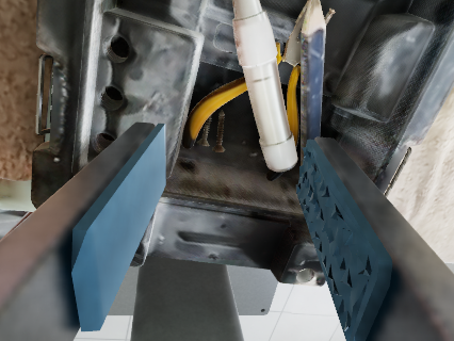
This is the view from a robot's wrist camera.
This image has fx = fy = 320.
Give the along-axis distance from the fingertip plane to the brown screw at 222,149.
11.1 cm

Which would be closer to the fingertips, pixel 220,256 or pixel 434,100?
Pixel 220,256

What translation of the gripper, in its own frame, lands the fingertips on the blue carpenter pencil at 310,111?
Right: 4.5 cm / down: 1.1 cm / forward: 10.3 cm

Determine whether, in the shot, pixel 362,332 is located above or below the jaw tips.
Below

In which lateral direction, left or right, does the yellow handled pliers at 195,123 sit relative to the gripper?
Left

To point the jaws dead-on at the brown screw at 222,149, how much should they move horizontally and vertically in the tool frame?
Left: 0.9 cm / down: 3.9 cm

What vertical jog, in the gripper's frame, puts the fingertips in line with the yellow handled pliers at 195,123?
Down: 1.8 cm

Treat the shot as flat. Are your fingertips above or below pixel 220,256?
Above

